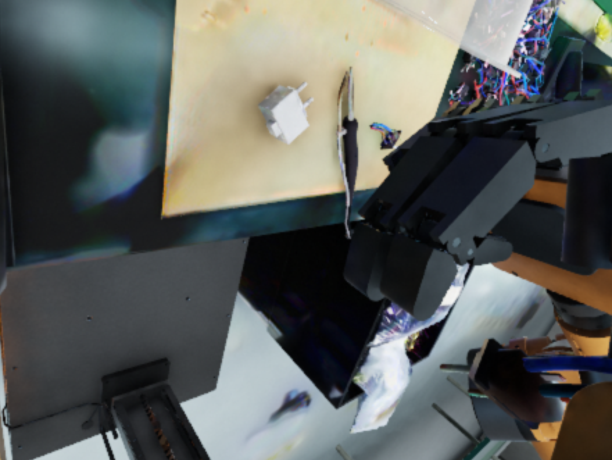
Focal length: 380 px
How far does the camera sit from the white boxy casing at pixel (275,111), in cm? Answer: 36.3
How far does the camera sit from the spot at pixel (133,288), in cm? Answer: 82.7
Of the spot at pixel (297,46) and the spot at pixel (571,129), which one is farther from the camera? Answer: spot at pixel (297,46)
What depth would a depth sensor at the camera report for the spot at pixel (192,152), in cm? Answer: 35.5
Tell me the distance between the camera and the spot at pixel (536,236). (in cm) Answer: 24.9
